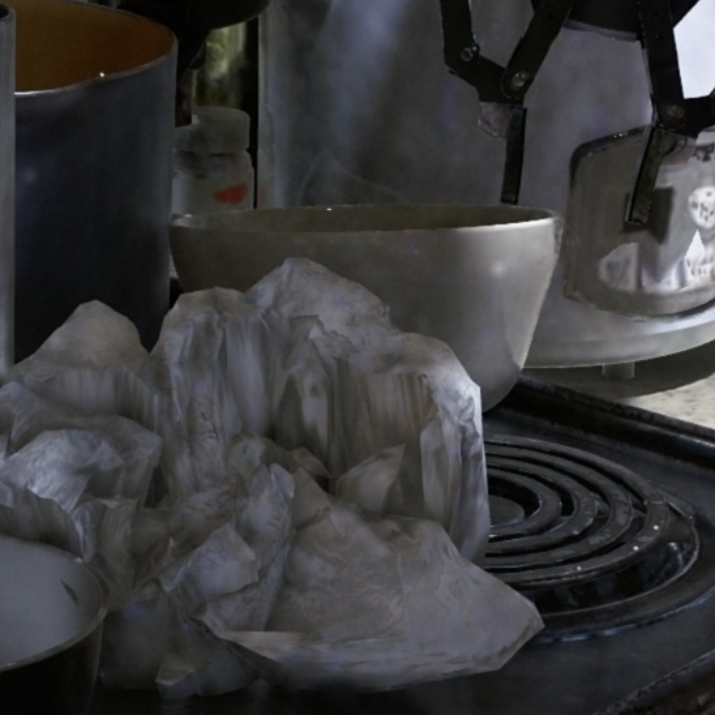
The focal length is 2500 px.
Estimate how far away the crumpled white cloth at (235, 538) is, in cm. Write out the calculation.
Real span ≈ 12.9 cm
Edges: (182, 293), (266, 682)
Apparent span = √((266 - 182)² + (682 - 293)²) = 398 px
Distance = focal length × real span / apparent span = 2500 × 12.9 / 398 = 81.0 cm
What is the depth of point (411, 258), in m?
0.916
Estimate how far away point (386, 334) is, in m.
0.824
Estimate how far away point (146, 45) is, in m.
1.038
